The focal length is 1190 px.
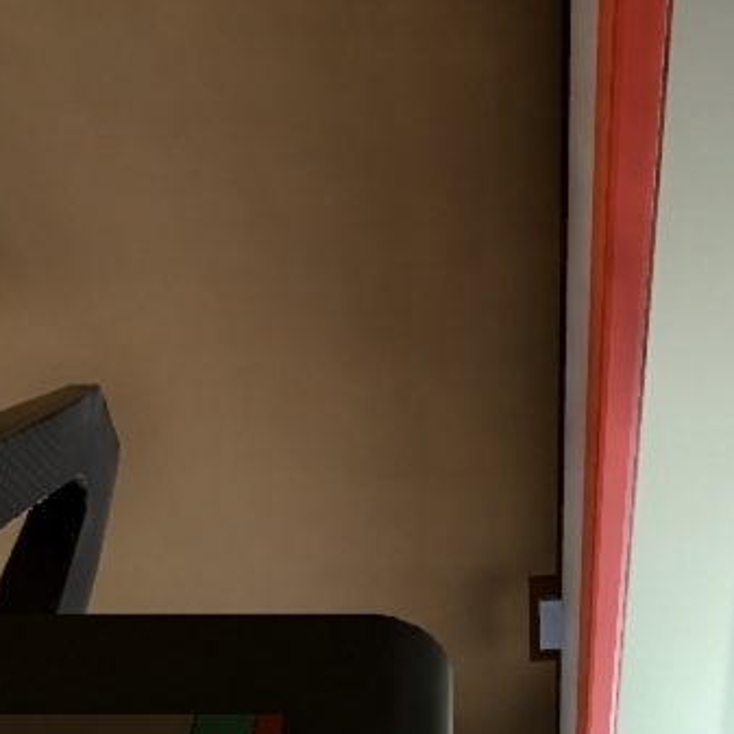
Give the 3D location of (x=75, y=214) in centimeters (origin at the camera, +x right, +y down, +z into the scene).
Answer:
(-3.8, -2.0, 15.8)

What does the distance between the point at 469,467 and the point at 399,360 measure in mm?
27

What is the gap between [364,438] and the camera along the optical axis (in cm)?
18.9

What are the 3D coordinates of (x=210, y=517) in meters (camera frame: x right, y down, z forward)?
(-0.026, 0.025, 0.203)

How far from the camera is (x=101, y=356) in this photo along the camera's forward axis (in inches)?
6.96

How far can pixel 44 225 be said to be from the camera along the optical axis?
0.524 ft

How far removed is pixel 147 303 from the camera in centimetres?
16.9

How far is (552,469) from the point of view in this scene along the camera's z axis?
194 millimetres

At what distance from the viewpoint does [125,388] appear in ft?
0.60

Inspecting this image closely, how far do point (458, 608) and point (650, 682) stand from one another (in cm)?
128.0

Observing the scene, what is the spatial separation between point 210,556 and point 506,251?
83mm

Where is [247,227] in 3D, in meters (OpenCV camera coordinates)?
(-0.016, -0.019, 0.159)

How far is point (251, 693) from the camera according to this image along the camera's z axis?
0.262 ft

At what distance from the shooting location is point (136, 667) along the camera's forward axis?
8.2cm

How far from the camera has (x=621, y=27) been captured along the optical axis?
9.7 centimetres

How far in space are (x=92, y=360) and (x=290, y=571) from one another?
58mm

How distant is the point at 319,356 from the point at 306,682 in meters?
0.10
